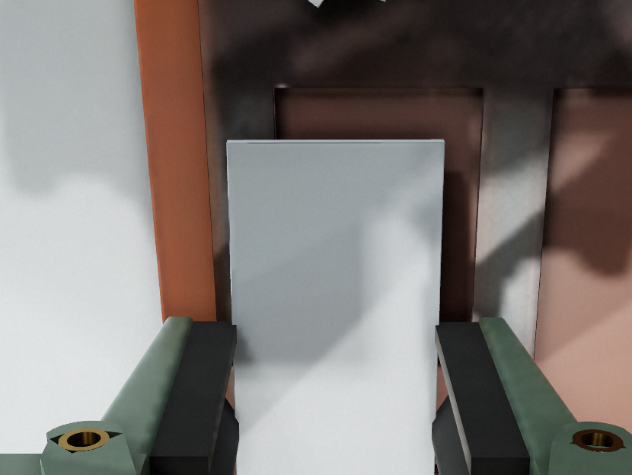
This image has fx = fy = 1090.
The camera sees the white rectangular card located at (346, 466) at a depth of 191 millimetres.
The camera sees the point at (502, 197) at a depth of 186 millimetres.
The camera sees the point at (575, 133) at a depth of 183 millimetres.
